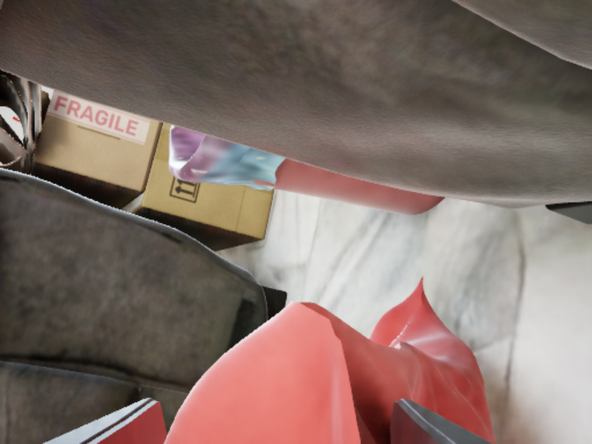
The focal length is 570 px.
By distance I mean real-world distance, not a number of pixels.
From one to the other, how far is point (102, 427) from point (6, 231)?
31.44 inches

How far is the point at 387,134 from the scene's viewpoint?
321mm

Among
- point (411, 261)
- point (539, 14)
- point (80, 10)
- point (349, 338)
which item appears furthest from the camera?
point (411, 261)

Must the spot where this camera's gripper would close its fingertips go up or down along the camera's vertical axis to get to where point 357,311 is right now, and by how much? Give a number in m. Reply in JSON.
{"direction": "down", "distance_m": 0.085}

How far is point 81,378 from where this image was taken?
0.804 meters

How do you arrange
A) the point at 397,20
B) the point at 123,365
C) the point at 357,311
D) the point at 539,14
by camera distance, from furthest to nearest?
the point at 123,365
the point at 357,311
the point at 397,20
the point at 539,14

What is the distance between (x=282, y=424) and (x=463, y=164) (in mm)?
309

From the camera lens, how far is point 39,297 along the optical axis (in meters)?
0.793

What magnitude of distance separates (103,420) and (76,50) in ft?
0.821

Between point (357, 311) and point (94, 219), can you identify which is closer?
point (357, 311)

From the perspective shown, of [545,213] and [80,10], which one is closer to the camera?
[80,10]

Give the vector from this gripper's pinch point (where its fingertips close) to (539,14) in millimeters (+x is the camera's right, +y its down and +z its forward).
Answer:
(76, -97, 64)

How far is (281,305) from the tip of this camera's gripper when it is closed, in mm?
874

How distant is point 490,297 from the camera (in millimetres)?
565

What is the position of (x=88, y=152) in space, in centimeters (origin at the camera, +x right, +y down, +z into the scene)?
(-36.7, -12.4, 101.4)

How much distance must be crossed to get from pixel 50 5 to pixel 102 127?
0.819 meters

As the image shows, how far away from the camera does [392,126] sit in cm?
30.3

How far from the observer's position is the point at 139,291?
2.799 feet

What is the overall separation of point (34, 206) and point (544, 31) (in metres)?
0.770

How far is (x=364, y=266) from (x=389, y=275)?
63mm

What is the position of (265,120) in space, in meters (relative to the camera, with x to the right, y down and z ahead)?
(-0.018, -0.061, 0.343)

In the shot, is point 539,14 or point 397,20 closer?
point 539,14

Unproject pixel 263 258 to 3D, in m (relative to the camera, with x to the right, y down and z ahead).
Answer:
(-0.065, 0.072, 1.129)

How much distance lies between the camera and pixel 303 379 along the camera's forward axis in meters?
0.073

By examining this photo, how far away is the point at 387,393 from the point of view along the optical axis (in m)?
0.113

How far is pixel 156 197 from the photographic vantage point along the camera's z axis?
105.8 centimetres

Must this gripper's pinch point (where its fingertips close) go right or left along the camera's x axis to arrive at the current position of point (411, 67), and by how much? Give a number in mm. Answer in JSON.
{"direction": "right", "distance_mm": 53}
